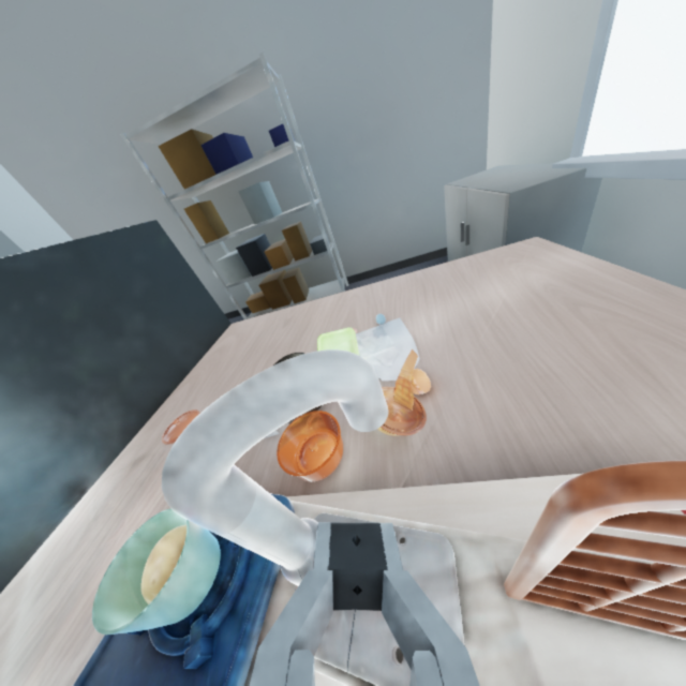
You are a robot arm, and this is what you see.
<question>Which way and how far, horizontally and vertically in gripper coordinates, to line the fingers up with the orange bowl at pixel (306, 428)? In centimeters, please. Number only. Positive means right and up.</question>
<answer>-6.3, -11.3</answer>
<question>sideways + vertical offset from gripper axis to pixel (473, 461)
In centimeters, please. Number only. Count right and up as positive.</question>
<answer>+14.9, -9.9</answer>
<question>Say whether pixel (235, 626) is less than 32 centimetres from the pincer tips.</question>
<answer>yep</answer>
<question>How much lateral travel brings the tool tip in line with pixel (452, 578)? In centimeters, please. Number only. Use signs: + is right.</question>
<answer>+5.4</answer>
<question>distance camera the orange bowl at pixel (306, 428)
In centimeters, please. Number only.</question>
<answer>35.9</answer>
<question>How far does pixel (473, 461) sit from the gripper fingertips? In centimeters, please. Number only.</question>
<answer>23.8</answer>
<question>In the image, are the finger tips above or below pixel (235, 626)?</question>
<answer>above</answer>
